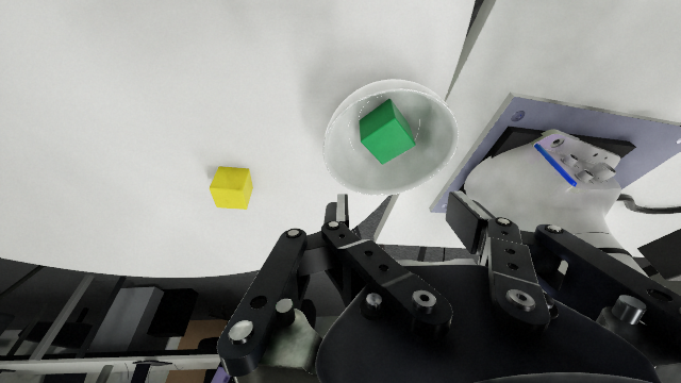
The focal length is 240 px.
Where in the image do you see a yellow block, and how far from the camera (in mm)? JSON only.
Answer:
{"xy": [228, 185], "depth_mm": 374}

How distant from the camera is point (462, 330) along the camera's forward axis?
6.8 centimetres

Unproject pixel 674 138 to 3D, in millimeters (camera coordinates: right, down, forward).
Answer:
(501, -79, 366)

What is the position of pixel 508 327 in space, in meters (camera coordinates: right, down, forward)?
(0.044, 0.036, 0.064)

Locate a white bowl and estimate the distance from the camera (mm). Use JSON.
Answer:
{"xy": [432, 134], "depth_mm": 315}

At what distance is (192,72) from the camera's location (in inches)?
11.29

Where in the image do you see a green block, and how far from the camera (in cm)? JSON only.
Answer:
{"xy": [395, 132], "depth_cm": 28.6}

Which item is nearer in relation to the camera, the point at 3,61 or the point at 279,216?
the point at 3,61

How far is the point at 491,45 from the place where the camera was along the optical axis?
27.4 cm

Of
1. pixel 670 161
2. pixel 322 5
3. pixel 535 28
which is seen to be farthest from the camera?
pixel 670 161

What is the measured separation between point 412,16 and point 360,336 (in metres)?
0.294

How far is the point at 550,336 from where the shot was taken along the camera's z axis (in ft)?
0.214

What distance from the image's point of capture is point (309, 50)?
27.2cm

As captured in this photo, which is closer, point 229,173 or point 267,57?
point 267,57

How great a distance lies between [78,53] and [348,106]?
1.005 ft

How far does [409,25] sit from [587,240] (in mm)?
305

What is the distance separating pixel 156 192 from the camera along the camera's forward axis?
443 millimetres

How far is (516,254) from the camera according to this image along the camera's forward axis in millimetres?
87

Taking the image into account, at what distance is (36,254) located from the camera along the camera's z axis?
608 mm

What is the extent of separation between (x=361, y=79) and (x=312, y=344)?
0.292 metres
